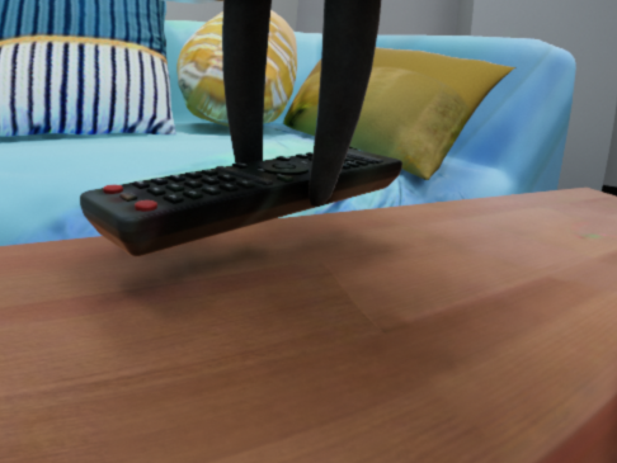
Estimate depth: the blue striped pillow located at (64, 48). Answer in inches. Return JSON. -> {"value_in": 26.9}
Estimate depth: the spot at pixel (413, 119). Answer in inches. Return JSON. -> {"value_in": 27.1}
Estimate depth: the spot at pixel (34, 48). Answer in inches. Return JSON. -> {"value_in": 25.9}
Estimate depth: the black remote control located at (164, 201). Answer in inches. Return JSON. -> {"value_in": 6.9}
